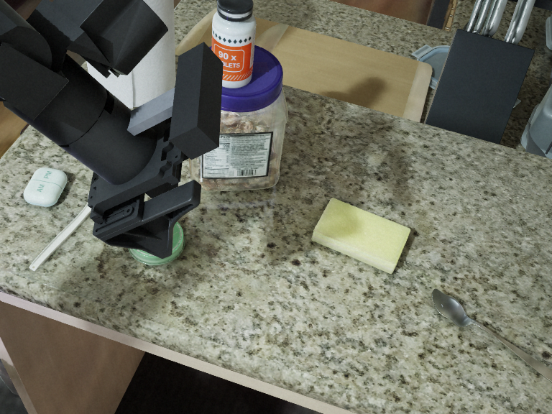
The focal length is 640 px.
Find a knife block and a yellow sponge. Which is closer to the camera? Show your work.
Knife block: pixel (485, 103), depth ≈ 105.2 cm
Yellow sponge: pixel (381, 238), depth ≈ 84.3 cm
Depths: 84.3 < 105.2
Answer: yellow sponge
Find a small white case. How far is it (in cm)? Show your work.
Position in the image: (47, 190)
Opposite edges: (30, 179), (61, 194)
Size in the image = √((61 - 30)² + (194 - 179)²) = 34 px
Actual size ≈ 4.4 cm
Distance from the camera = focal length × actual size / size in the image = 640 × 4.4 / 34 = 82.8 cm
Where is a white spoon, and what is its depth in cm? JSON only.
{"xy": [53, 244], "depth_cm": 81.0}
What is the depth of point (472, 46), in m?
1.039
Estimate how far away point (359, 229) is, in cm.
84.9
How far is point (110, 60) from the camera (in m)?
0.453
